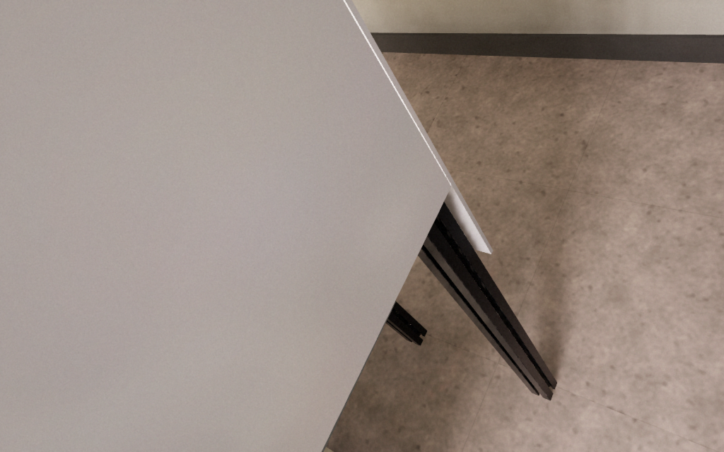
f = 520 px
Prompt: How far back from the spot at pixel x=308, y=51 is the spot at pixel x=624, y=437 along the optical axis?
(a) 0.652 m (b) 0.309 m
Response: a

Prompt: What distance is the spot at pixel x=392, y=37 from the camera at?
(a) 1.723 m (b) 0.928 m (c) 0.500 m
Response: a

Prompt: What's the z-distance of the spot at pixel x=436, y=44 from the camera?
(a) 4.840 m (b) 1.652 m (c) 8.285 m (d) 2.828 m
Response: b

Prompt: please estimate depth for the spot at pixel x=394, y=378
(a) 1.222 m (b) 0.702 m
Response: a

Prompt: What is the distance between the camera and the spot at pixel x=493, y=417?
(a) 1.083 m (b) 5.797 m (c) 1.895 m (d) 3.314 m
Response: a

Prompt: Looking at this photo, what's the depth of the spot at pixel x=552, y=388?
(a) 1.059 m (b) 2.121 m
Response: a

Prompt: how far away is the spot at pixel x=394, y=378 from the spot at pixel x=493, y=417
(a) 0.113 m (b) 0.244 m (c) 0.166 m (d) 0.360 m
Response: b

